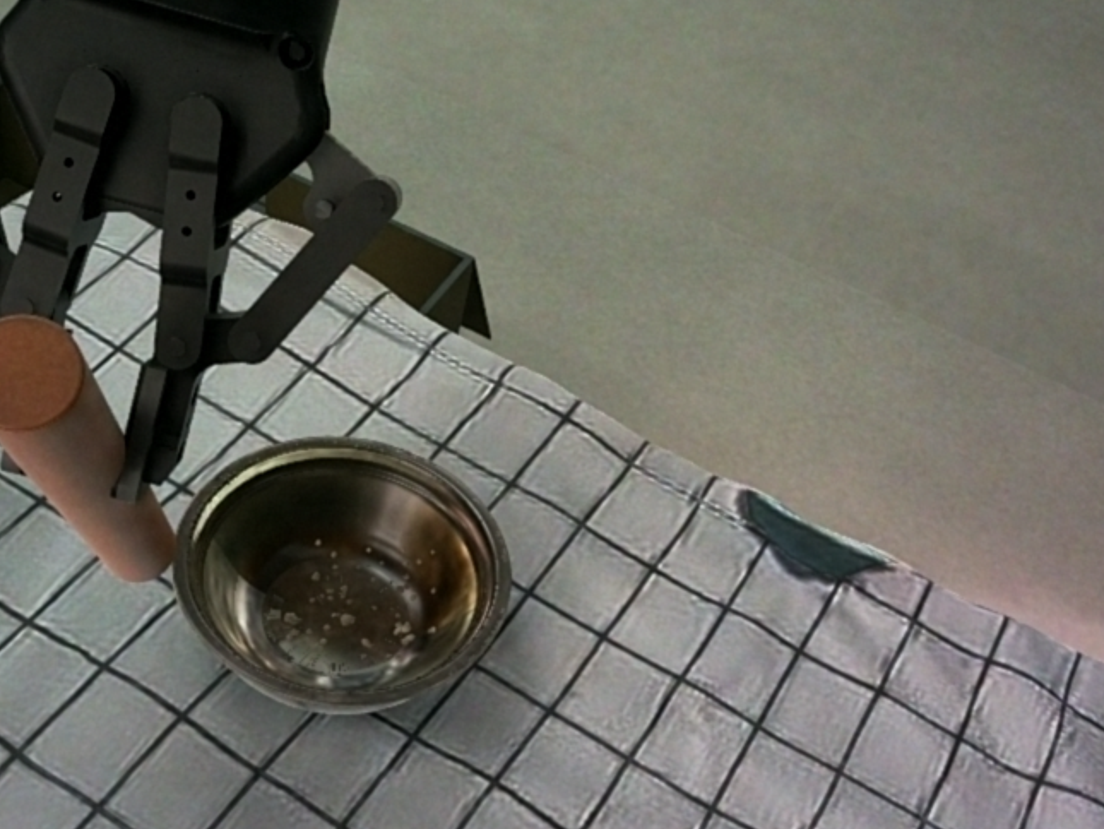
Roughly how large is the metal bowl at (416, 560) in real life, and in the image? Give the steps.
Physical size ≈ 13.3 cm
Edges: (171, 575), (511, 575)
Apparent size = 511 - 171 = 340 px
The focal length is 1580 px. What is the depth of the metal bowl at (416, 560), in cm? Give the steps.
Distance = focal length · physical size / apparent size = 1580 · 13.3 / 340 = 61.8 cm
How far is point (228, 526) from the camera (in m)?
0.645
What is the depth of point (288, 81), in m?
0.394
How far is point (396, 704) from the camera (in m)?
0.616
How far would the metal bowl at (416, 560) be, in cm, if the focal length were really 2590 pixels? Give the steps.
Distance = focal length · physical size / apparent size = 2590 · 13.3 / 340 = 101.3 cm
